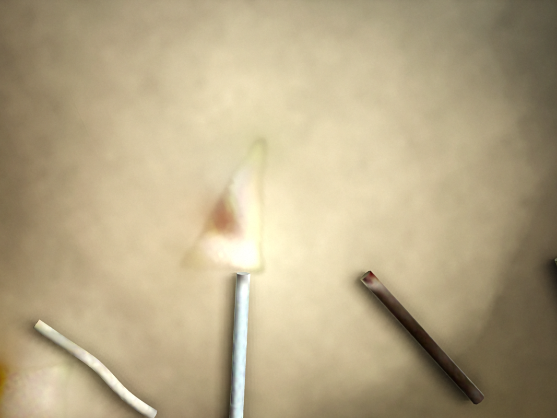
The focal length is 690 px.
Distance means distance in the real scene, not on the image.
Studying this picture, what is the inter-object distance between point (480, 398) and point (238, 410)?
7.8 cm

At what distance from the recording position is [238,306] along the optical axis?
0.22m

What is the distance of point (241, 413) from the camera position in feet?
0.75

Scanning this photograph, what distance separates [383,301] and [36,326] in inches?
4.40

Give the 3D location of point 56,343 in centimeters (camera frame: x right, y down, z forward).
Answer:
(-7.2, 4.4, 22.4)

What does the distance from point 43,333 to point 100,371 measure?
0.02m

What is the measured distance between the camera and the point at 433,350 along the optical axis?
0.22 meters

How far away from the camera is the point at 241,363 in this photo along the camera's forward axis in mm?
225

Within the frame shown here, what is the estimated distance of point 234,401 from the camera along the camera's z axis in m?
0.23

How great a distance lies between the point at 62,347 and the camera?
0.736 feet

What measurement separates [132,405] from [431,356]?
0.10 metres

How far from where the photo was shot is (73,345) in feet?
0.74

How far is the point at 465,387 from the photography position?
0.738ft

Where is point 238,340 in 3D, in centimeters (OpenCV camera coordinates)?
(-1.3, 4.3, 22.4)

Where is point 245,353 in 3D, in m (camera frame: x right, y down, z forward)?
(-0.011, 0.047, 0.226)

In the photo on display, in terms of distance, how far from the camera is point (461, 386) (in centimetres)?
22.5
